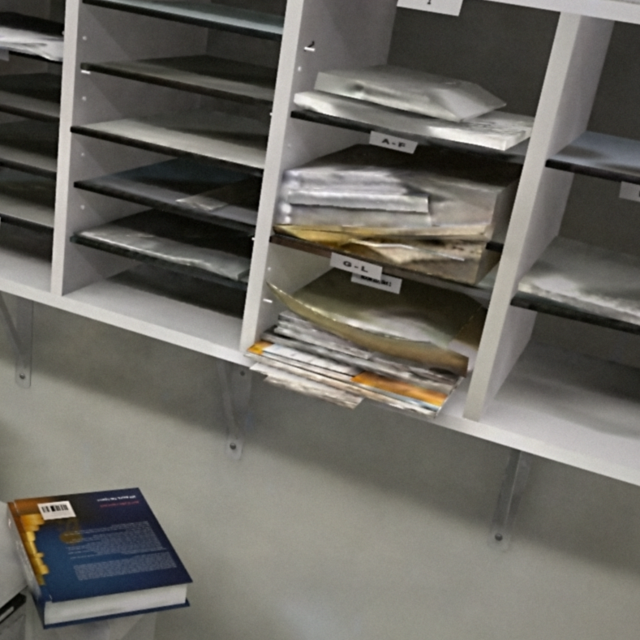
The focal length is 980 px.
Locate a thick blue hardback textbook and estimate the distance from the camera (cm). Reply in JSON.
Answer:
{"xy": [64, 555], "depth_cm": 124.6}

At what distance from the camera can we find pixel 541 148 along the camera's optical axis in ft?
2.928

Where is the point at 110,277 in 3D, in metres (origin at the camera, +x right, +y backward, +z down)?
(-0.263, -1.220, -0.054)

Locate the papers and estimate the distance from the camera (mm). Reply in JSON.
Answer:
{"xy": [35, 43], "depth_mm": 1050}

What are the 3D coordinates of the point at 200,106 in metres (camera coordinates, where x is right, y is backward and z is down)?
(-0.161, -1.330, -0.286)

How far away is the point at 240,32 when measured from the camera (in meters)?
0.969

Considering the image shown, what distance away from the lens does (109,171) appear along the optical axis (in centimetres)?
115.6

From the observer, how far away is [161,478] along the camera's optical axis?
5.013 ft

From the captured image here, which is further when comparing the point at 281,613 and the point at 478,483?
the point at 281,613

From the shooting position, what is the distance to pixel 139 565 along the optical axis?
125.0 centimetres

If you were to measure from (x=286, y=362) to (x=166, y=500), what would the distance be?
611 millimetres

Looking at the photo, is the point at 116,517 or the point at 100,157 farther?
the point at 116,517

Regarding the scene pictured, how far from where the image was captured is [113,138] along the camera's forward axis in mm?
1040

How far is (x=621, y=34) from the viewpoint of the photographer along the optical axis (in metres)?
1.125

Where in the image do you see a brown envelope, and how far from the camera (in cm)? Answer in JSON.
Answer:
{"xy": [461, 350], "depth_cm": 106.5}

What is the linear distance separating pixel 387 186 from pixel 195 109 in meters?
0.438

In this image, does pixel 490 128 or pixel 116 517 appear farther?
pixel 116 517

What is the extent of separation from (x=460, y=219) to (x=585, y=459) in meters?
0.262

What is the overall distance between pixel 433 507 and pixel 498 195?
0.577 m

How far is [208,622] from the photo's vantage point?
157.3cm
